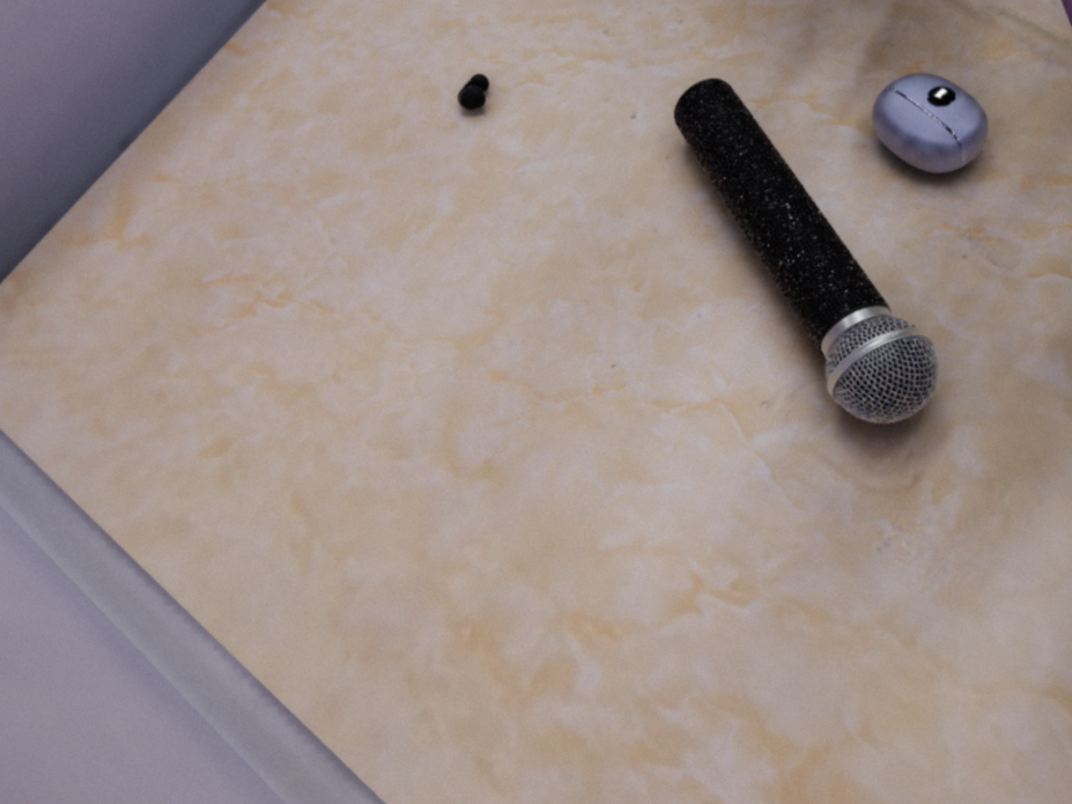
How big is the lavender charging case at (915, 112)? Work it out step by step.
True size: about 6.3 cm
Edges: (882, 90), (977, 153)
Size in the image = sqrt((977 - 882)^2 + (153 - 90)^2) = 114 px
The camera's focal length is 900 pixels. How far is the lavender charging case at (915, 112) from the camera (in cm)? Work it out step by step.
Distance from the camera = focal length * true size / size in the image = 900 * 6.3 / 114 = 49.7 cm
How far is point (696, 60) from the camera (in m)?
0.593
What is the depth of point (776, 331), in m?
0.484
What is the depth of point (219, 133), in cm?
69.8
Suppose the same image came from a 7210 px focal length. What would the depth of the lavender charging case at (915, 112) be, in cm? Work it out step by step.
Distance from the camera = focal length * true size / size in the image = 7210 * 6.3 / 114 = 398.4 cm
